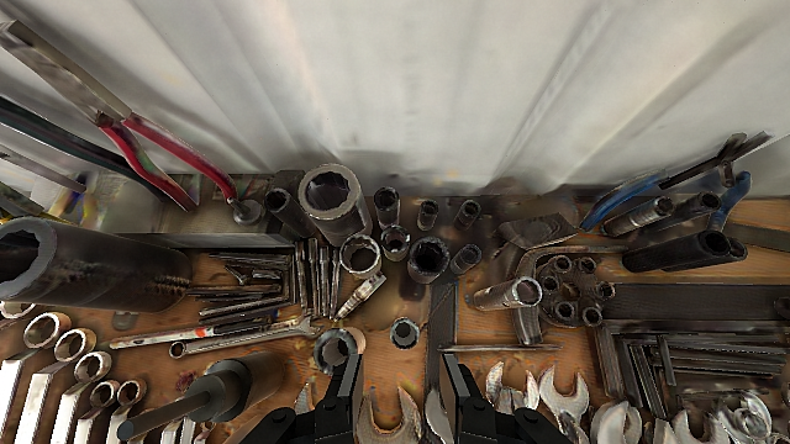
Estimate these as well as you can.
- Quick one: lateral offset from the jaws to the open end wrench at pixel <567, 403> in centimeters? No need to be exact. Spell it out.
- Fourteen centimetres right.
- How far forward must the end effector still travel before its fingertips draw level with the dark hollow cylinder at pixel <48, 248> in centimeters? No need to be exact. Spell it out.
- Two centimetres.
- For the deep black socket at pixel <686, 253>, what's the left/right correction for the gripper in centimeters? No need to be exact. Spell it out.
- Twenty-two centimetres right.
- Tell me how to nudge the arm so it's aiming right at the dark hollow cylinder at pixel <48, 248>. Give it in centimeters. No need to be exact. Spell it out.
- Twenty-one centimetres left / seven centimetres up.
- To aim at the surface at <138, 131>, where should the TCP go, across and up or down in centimeters? No need to be exact. Spell it out.
- Sixteen centimetres left / fourteen centimetres up.
- how far do I still have to push forward to be even with the deep black socket at pixel <686, 253>
Give it in centimeters. No need to be exact. Spell it out.
- Six centimetres.
